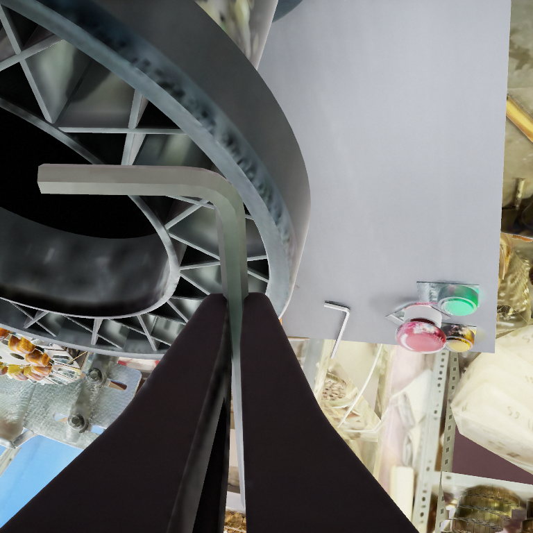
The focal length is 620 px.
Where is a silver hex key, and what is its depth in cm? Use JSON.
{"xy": [347, 311], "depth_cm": 51.6}
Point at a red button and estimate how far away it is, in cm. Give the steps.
Location: (421, 342)
Edges: (395, 336), (446, 336)
Span in the image = 446 − 395 = 51 px
Real span ≈ 3.9 cm
Depth = focal length × real span / span in the image = 620 × 3.9 / 51 = 47.4 cm
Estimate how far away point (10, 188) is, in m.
0.216
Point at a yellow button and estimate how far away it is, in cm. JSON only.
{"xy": [462, 343], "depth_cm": 50.1}
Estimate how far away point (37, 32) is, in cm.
10.8
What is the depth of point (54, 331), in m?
0.224
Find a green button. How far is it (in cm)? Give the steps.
Location: (455, 305)
Edges: (440, 307), (473, 307)
Span in the image = 473 − 440 = 33 px
Real span ≈ 2.3 cm
Depth = focal length × real span / span in the image = 620 × 2.3 / 33 = 43.2 cm
